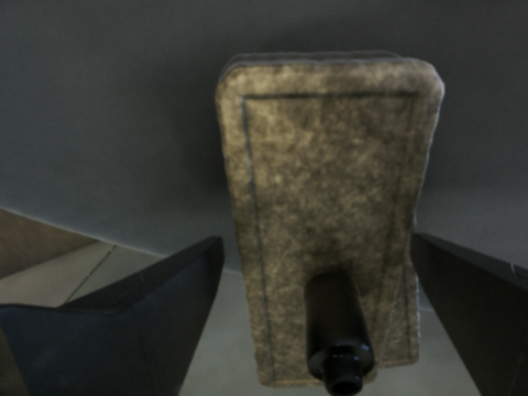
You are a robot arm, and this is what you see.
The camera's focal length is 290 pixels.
Relative to the gripper, the point at (41, 21) is on the left.
The horizontal and vertical correction to target the point at (385, 34) is 3 cm to the right and 8 cm up.
The gripper, to aim squarely at the point at (41, 21), must move in the image up.
The approach-axis offset between the TCP and the point at (385, 34) is 3 cm.
Along the gripper's pointing direction, the point at (41, 21) lies ahead of the fingertips by 2 cm.
